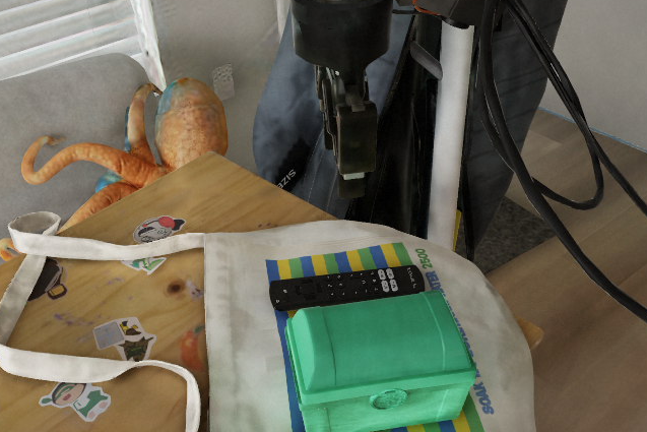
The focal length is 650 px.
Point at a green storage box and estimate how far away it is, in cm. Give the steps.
Position in the image: (424, 382)
Edge pixels: (293, 376), (469, 351)
Apparent size = √((469 − 293)² + (376 − 351)²) = 178 px
True size ≈ 13.3 cm
Depth = focal length × true size ÷ apparent size = 650 × 13.3 ÷ 178 = 48.6 cm
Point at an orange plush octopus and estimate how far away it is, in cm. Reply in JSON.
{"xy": [177, 123], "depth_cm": 149.3}
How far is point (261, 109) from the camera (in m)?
1.037
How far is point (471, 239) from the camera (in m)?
1.045
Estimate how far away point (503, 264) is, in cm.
203.1
